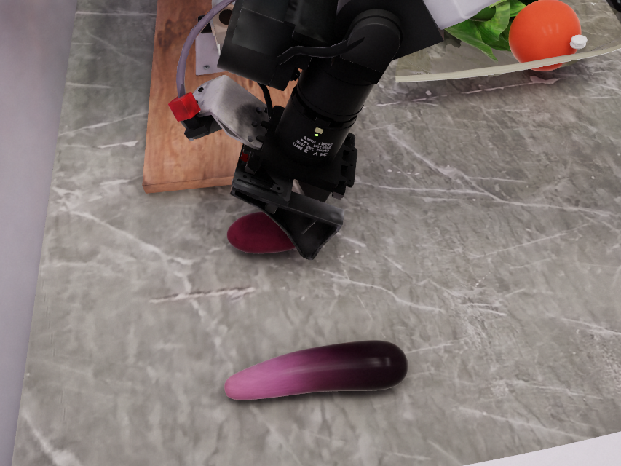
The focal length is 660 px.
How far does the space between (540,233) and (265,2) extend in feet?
1.192

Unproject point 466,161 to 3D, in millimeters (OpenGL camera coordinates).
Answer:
(169, 78, -727)

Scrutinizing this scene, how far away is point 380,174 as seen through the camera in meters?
0.726

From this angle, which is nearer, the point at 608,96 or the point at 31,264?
the point at 31,264

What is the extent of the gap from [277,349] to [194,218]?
18.1 cm

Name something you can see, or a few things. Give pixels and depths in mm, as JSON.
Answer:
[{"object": "purple fake food", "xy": [341, 365], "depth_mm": 559}]

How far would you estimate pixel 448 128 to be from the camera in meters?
0.756

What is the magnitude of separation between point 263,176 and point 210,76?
0.983 feet

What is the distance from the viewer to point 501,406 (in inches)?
22.41

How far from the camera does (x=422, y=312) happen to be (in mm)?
626

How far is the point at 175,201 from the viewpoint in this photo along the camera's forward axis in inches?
28.59

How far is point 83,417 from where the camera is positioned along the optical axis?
1.939 feet

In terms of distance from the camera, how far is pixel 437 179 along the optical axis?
28.16 inches

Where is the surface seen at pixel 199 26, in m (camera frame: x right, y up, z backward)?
(-0.096, 0.179, -0.575)

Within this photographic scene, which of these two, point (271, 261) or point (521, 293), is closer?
point (521, 293)

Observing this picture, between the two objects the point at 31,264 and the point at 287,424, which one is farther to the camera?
the point at 31,264

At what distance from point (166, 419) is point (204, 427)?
0.117ft

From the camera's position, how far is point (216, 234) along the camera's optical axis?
0.696m
